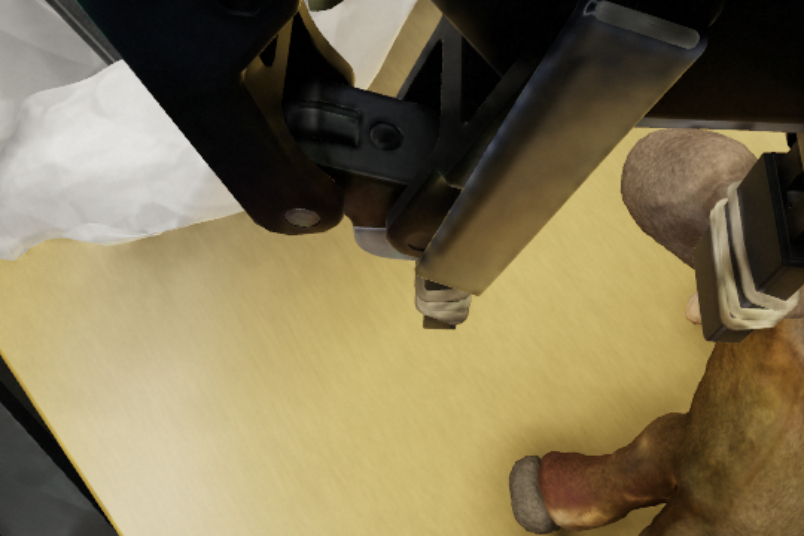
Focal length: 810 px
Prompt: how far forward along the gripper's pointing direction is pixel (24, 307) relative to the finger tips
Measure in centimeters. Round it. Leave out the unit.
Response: 19

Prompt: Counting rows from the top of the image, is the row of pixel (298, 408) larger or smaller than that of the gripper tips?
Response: larger

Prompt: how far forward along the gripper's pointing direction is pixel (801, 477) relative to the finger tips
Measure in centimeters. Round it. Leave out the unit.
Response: 8

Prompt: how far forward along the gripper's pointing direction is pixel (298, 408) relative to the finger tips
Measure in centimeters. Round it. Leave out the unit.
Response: 18

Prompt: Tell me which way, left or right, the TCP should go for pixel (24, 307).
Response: left

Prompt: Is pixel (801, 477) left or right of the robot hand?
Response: right

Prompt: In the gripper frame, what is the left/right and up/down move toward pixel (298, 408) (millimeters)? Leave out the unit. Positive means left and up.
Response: +82, +27

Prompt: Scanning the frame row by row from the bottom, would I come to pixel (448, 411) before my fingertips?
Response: yes

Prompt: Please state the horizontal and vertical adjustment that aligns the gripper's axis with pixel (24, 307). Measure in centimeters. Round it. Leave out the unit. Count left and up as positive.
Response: +21, +8

